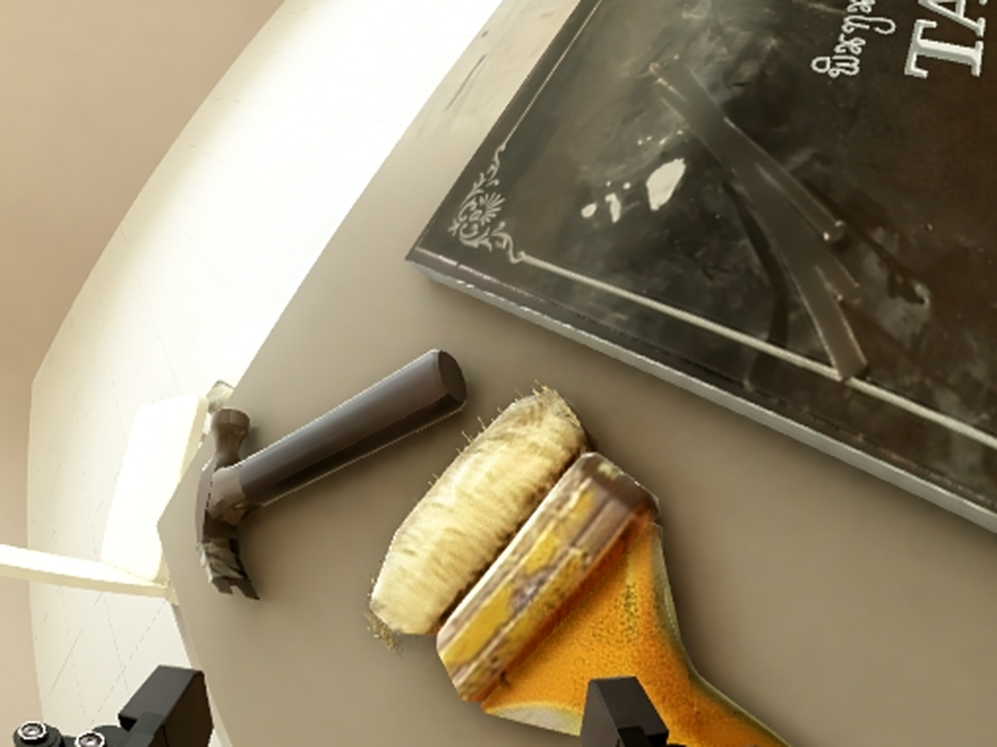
How far do the fingertips need to slide left or right to match up with the spot at pixel 722,384? Tell me briefly. 99 millimetres right, approximately.
In the left-right direction, how far is the spot at pixel 970,242 from the fingers? Tell me briefly. Roughly 175 millimetres right for the spot at pixel 970,242.
Relative to the gripper's current aim, how far over and up or down is the spot at pixel 478,488? Tell me briefly. Move 24 millimetres right and 7 millimetres up to align with the spot at pixel 478,488.
Is the spot at pixel 970,242 still farther away than 80 millimetres along the line the tool tip is pointing? no
Would a 55 millimetres advance of the TCP along its approach vector fall short of the spot at pixel 478,488? yes
Robot, how far up or down in your own frame do you need to shift to line up with the spot at pixel 970,242? Tell me briefly. 94 millimetres up relative to the gripper axis.
